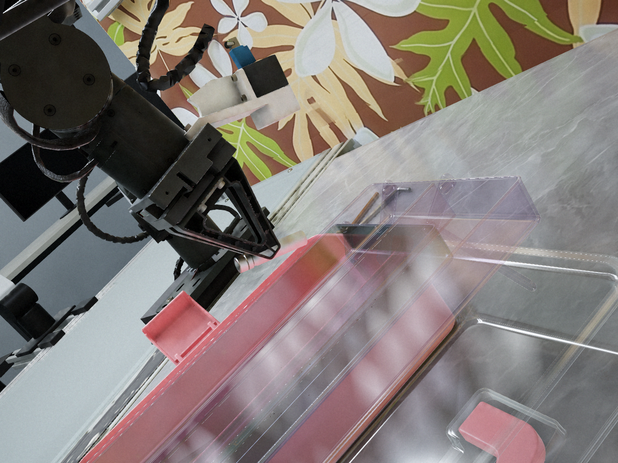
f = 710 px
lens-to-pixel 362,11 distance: 93.8 cm
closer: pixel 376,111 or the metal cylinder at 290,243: the metal cylinder at 290,243
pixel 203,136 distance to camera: 45.7 cm
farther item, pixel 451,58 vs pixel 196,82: pixel 196,82
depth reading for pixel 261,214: 50.9 cm
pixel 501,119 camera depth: 73.7 cm
